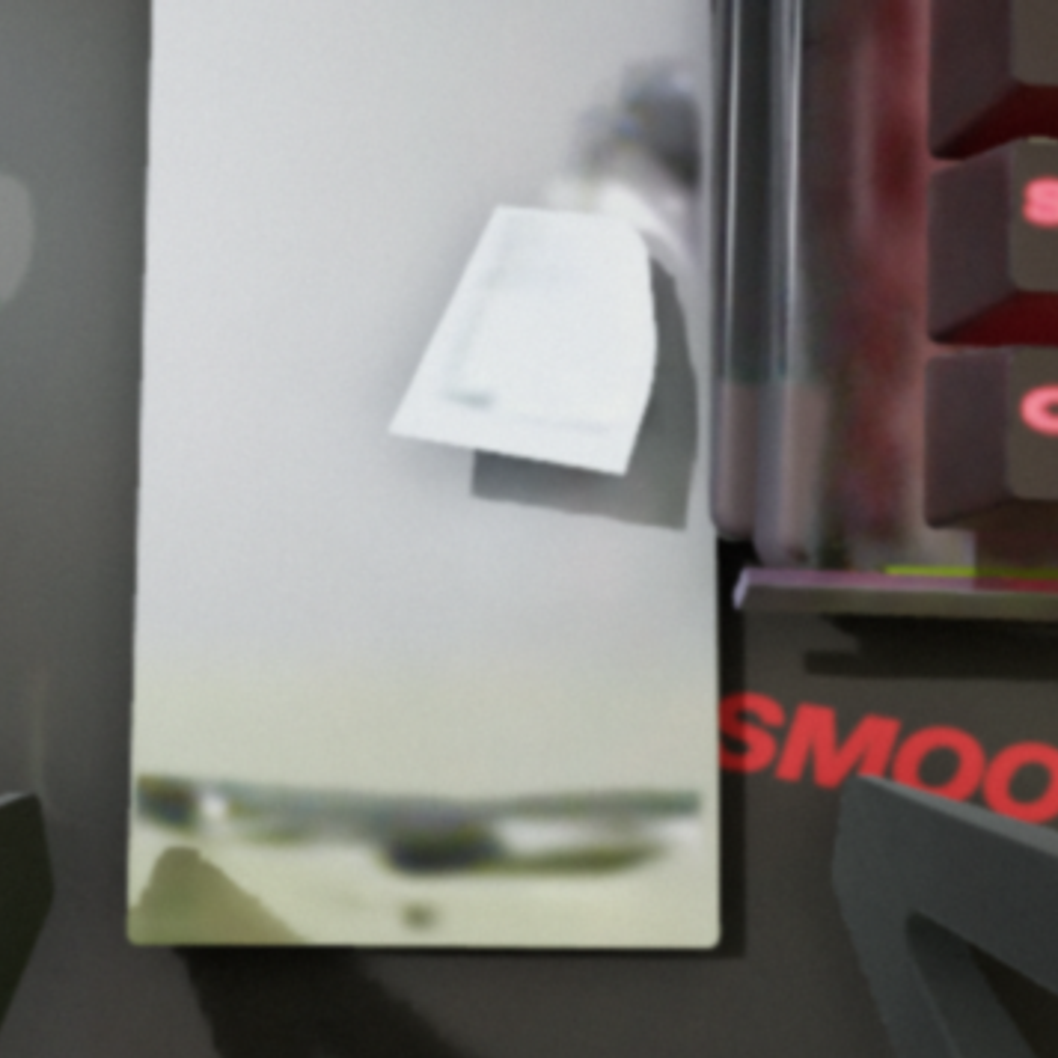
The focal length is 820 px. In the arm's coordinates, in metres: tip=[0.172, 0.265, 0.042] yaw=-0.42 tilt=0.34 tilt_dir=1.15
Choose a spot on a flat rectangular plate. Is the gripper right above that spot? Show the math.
Flat rectangular plate: at (456, 687)
Spot straight below the gripper: (441, 811)
Gap right in the picture ≈ 0.002 m
Gap up in the picture ≈ 0.015 m
Picture right, in the arm's axes = (cos(yaw), sin(yaw)) = (cos(-0.42), sin(-0.42)) = (0.913, -0.408)
Picture up, in the arm's axes = (-sin(yaw), cos(yaw)) = (0.408, 0.913)
Move = gap right · picture right + gap up · picture up = 0.002 · (0.913, -0.408) + 0.015 · (0.408, 0.913) = (0.008, 0.013) m
New position = tip + move = (0.172, 0.265) + (0.008, 0.013) = (0.180, 0.278) m
Length of the move = √(0.008² + 0.013²) = 0.015 m
Lined up (within 0.02 m)? 0.015 < 0.02, so yes
